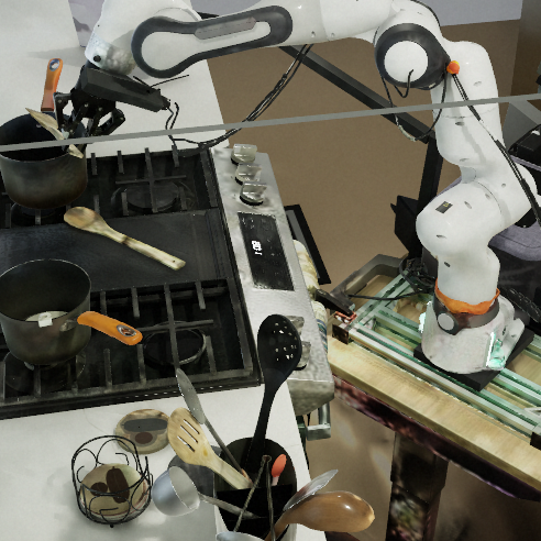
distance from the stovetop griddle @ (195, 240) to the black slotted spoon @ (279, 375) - 2 ft
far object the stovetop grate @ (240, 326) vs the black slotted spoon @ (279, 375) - The stovetop grate
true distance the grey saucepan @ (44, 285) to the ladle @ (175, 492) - 2 ft
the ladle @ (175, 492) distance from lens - 5 ft
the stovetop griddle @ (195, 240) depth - 7 ft
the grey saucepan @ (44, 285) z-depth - 7 ft
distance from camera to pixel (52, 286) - 7 ft
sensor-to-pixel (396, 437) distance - 8 ft
